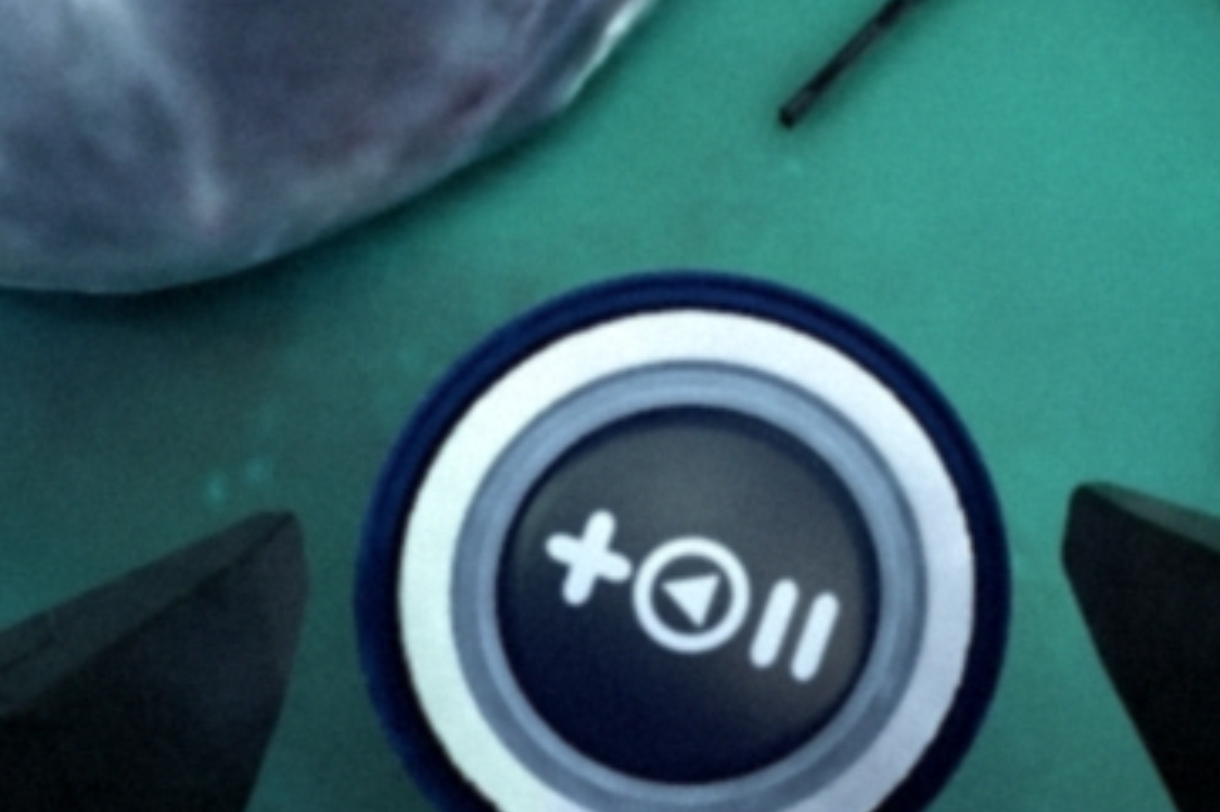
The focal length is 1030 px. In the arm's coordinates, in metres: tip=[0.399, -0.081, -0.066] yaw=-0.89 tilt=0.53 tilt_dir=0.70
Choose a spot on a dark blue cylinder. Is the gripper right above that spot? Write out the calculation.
Dark blue cylinder: at (807, 550)
Where the gripper would land: (688, 555)
Gap right in the picture ≈ 0.015 m
Gap up in the picture ≈ -0.001 m
Picture right, in the arm's axes = (cos(yaw), sin(yaw)) = (cos(-0.89), sin(-0.89)) = (0.629, -0.777)
Picture up, in the arm's axes = (-sin(yaw), cos(yaw)) = (0.777, 0.629)
Move = gap right × picture right + gap up × picture up = 0.015 × (0.629, -0.777) + (-0.001) × (0.777, 0.629) = (0.009, -0.012) m
New position = tip + move = (0.399, -0.081) + (0.009, -0.012) = (0.408, -0.093) m
Length of the move = √(0.009² + (-0.012)²) = 0.015 m
Lined up (within 0.02 m)? 0.015 < 0.02, so yes
